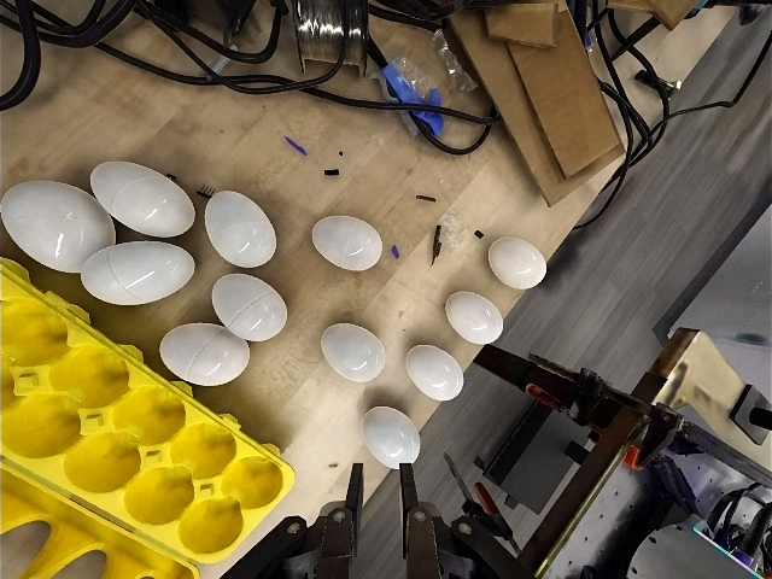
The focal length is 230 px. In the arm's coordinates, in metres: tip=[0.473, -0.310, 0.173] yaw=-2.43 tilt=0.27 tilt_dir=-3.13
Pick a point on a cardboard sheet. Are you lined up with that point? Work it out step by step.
Cardboard sheet: pixel (567, 130)
Spot straight below the gripper: (364, 402)
Gap right in the picture ~ 0.205 m
Gap up in the picture ~ 0.281 m
Picture right, in the arm's axes = (cos(yaw), sin(yaw)) = (cos(-2.43), sin(-2.43)) = (-0.757, -0.653)
Picture up, in the arm's axes = (-sin(yaw), cos(yaw)) = (0.653, -0.757)
Move = gap right * picture right + gap up * picture up = 0.205 * (-0.757, -0.653) + 0.281 * (0.653, -0.757) = (0.028, -0.347) m
Goal = tip + move = (0.473, -0.310) + (0.028, -0.347) = (0.501, -0.657) m
Distance to move = sqrt(0.028**2 + (-0.347)**2) = 0.348 m
Lined up (within 0.02 m)? 0.348 >= 0.02, so no
